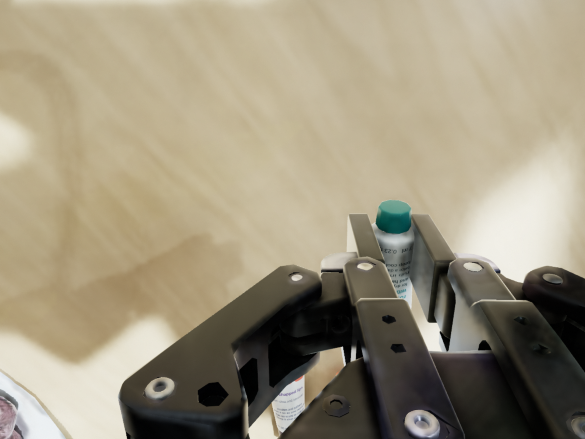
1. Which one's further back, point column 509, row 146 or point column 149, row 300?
point column 149, row 300
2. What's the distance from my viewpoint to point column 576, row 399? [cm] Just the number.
7.5
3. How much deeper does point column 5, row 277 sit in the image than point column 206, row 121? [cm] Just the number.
3.8
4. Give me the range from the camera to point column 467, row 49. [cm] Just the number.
20.5
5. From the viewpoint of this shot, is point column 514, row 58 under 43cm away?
Yes.
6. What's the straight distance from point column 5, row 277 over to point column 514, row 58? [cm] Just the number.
29.0
